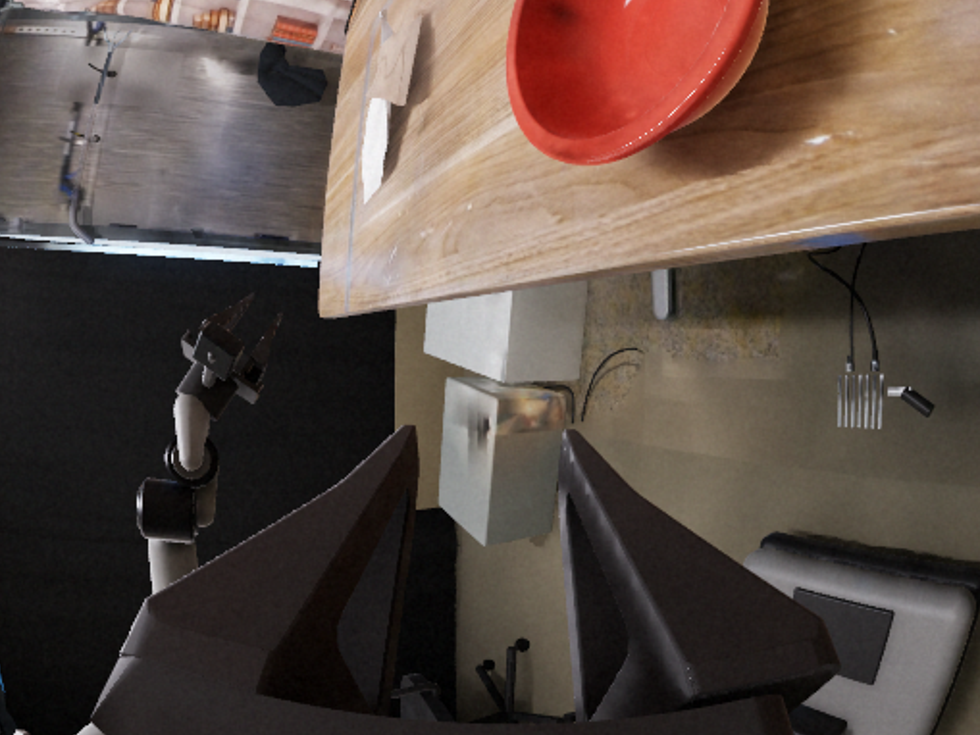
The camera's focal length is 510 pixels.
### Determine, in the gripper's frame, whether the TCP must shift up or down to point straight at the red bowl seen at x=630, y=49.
It's up in the gripper's frame.

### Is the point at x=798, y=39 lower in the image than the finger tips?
No.

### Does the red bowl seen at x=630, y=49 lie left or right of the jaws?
Right, judging by the image.

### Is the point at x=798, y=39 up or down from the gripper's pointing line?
Move up.

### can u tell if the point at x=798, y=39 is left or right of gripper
Right for the point at x=798, y=39.

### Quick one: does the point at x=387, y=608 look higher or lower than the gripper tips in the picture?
The point at x=387, y=608 is lower in the picture.

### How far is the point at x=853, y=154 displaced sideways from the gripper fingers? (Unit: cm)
Something like 12.6cm right.

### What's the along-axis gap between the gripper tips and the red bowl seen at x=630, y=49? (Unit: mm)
Looks like 187mm.

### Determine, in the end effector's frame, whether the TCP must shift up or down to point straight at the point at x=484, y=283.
It's down.

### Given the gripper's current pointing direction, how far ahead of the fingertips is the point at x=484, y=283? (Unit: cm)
About 24.4cm.

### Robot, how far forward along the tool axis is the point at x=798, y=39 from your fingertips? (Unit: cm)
Close to 10.4cm.

